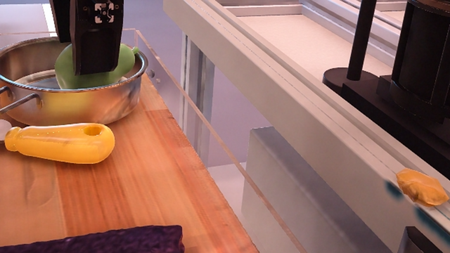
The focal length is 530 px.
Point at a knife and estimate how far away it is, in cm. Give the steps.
Location: (90, 145)
Edge pixels: (56, 160), (57, 125)
Apparent span = √((57 - 56)² + (160 - 125)²) = 35 px
Physical span ≈ 1.9 cm
Depth = focal length · physical span / apparent span = 530 · 1.9 / 35 = 28.8 cm
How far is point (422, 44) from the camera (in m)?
0.343
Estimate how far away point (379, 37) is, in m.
0.615
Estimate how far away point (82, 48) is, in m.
0.304
